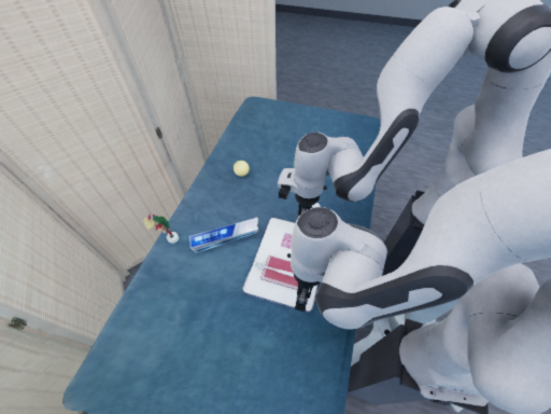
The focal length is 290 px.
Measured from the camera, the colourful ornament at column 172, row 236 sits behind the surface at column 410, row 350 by 249 millimeters.
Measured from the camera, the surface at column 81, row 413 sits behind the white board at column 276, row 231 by 251 millimeters.
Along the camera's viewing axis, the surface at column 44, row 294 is 920 millimeters out.
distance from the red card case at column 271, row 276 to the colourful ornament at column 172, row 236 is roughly 369 millimeters
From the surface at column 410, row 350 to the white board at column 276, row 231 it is 524 millimeters.
